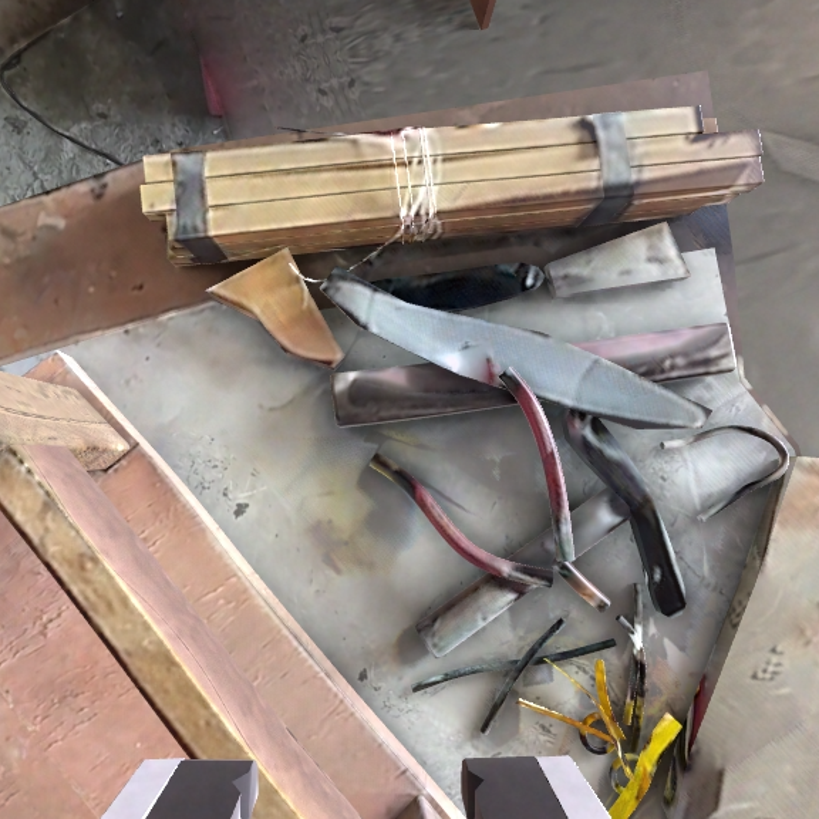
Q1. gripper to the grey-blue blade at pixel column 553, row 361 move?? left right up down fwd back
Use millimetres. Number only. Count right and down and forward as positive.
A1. [+104, -99, +240]

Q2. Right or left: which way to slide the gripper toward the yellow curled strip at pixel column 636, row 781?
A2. right

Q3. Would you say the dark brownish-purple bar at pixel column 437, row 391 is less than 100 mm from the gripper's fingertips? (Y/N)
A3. N.

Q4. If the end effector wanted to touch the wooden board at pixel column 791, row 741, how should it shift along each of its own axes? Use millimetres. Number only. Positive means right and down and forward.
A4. [+240, +117, +250]

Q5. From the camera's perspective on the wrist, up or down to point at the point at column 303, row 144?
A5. up

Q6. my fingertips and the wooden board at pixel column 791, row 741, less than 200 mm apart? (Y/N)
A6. N.

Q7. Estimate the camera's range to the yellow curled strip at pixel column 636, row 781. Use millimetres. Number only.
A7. 331

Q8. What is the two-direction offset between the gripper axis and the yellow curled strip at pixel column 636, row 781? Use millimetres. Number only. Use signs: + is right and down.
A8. [+152, +140]

